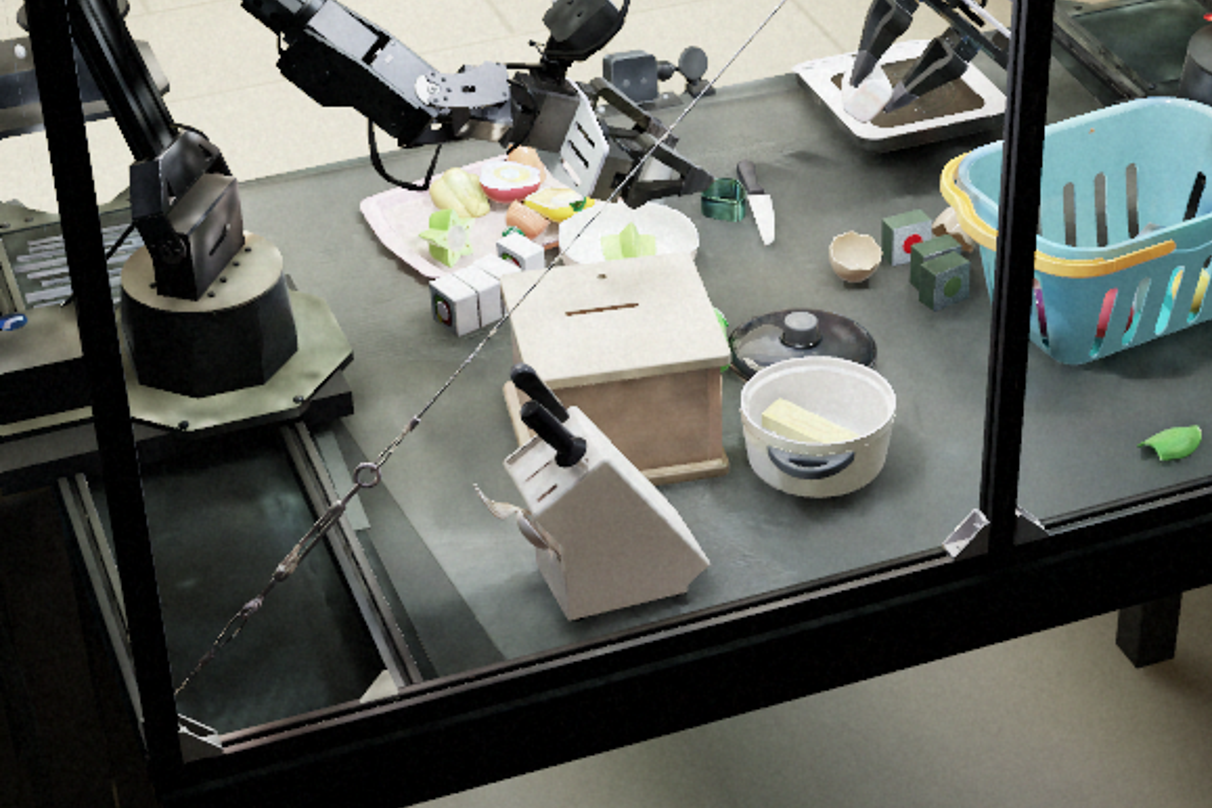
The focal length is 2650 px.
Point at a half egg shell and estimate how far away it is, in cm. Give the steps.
Position in the image: (844, 250)
Opposite edges: (828, 257), (881, 257)
Span in pixels = 881 - 828 = 53 px
Physical span ~ 4.4 cm
Distance from the camera = focal length * physical span / span in pixels = 2650 * 4.4 / 53 = 220.0 cm
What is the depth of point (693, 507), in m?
1.96
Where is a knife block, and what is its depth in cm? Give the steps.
Position in the image: (603, 553)
Opposite edges: (536, 560), (650, 484)
Span in pixels = sqrt((650 - 536)**2 + (560 - 484)**2) = 137 px
Physical span ~ 10.0 cm
Distance from the camera = focal length * physical span / span in pixels = 2650 * 10.0 / 137 = 193.4 cm
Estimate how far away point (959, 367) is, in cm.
210.6
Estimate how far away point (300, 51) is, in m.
1.87
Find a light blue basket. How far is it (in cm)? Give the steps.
Position in the image: (1204, 132)
Opposite edges: (1162, 334), (1180, 98)
Span in pixels = sqrt((1180 - 1162)**2 + (334 - 98)**2) = 237 px
Physical span ~ 20.2 cm
Distance from the camera = focal length * physical span / span in pixels = 2650 * 20.2 / 237 = 225.9 cm
